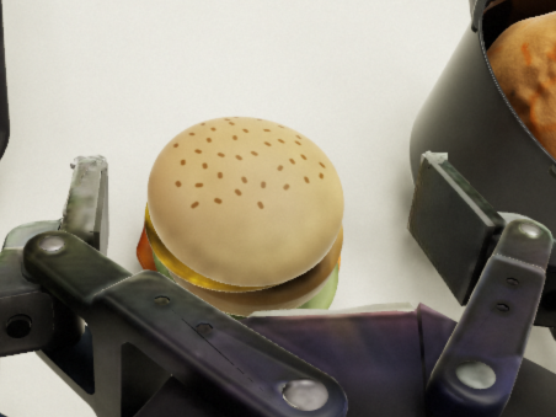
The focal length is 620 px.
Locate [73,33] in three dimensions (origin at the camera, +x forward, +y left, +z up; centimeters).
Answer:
(31.6, 11.1, 9.5)

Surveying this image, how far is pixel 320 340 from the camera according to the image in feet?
0.328

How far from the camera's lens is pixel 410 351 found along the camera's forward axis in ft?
0.328

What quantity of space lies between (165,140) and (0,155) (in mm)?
79

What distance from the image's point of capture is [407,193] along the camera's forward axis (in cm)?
28.6

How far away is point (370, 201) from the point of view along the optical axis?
11.06 inches

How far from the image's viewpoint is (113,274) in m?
0.103

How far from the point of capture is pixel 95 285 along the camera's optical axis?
0.100 m

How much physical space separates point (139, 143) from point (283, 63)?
0.306 ft

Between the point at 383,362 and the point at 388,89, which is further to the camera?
the point at 388,89

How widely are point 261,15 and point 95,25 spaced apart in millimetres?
96

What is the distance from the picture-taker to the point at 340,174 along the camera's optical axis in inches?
11.30

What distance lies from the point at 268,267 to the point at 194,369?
0.354ft

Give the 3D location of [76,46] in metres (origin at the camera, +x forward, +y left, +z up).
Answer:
(0.311, 0.106, 0.086)

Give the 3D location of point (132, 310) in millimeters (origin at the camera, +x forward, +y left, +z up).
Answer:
(90, 21, -15)

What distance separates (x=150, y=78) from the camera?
304 mm

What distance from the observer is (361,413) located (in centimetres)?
8.6

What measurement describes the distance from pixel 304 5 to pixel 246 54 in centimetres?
6.0

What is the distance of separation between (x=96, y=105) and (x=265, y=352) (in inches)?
9.12
